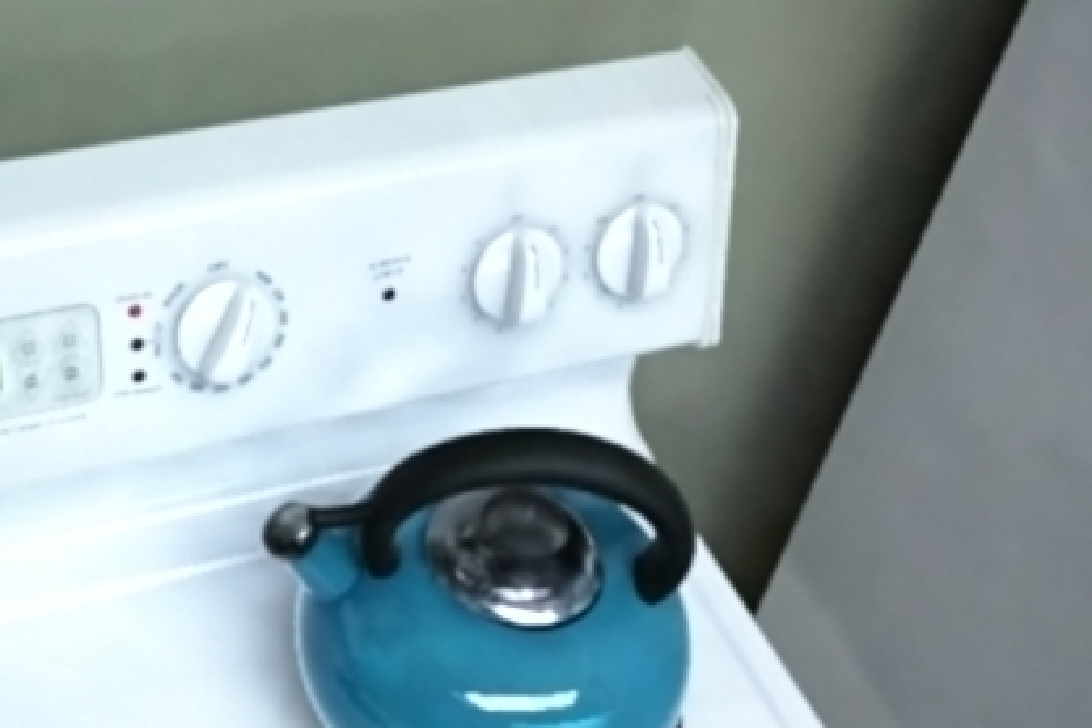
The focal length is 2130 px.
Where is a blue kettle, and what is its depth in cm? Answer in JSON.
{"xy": [415, 692], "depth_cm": 100.6}
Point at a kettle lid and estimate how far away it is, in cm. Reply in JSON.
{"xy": [470, 546], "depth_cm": 102.3}
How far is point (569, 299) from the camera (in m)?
1.119
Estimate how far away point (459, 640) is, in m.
1.010
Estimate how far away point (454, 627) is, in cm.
101.4
